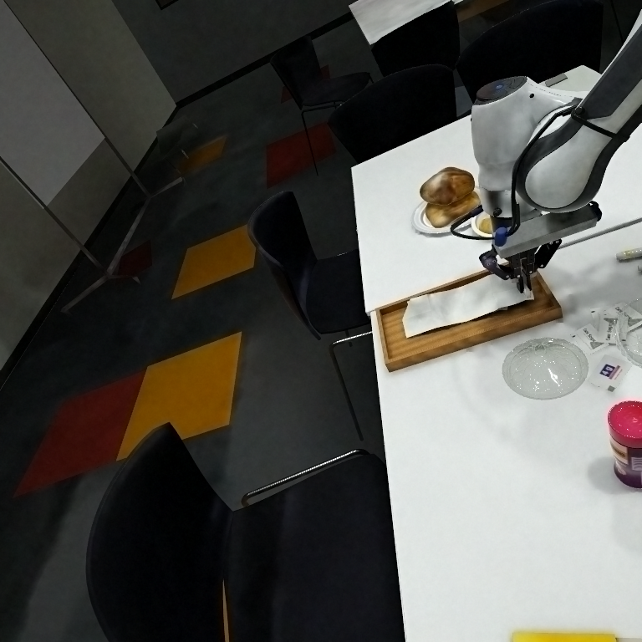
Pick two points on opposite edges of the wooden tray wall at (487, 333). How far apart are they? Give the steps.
Actual size ≈ 30.2 cm
Edge pixels: (390, 365), (561, 310)
Size in the image = √((561 − 390)² + (365 − 310)²) = 180 px
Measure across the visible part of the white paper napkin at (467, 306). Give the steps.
Actual size ≈ 6.7 cm
Edge pixels: (461, 286), (471, 320)
Size in the image = √((471 − 461)² + (320 − 286)²) = 35 px
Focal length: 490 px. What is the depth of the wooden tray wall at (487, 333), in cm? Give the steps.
Distance = focal length × actual size / size in the image = 490 × 30.2 / 180 = 82.2 cm
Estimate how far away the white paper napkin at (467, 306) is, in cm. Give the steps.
Distance = focal length × actual size / size in the image = 490 × 6.7 / 35 = 93.8 cm
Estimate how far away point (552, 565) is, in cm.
57.6
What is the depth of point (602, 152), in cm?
53.0
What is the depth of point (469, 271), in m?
1.00
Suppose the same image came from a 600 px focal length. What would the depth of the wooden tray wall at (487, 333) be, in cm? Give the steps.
Distance = focal length × actual size / size in the image = 600 × 30.2 / 180 = 100.7 cm
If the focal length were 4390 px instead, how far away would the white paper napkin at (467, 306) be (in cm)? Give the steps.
Distance = focal length × actual size / size in the image = 4390 × 6.7 / 35 = 840.4 cm
